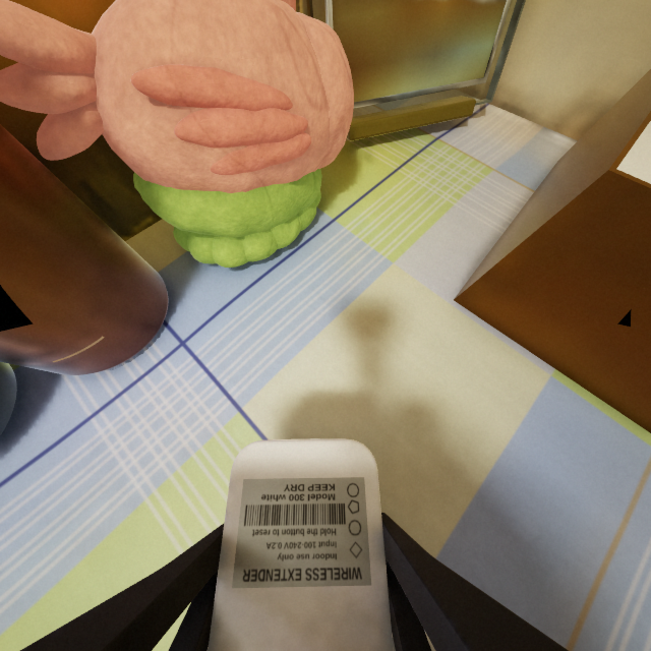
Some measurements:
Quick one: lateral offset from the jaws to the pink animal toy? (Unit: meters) 0.061 m to the left.
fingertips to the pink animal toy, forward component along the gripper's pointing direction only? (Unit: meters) Approx. 0.036 m.
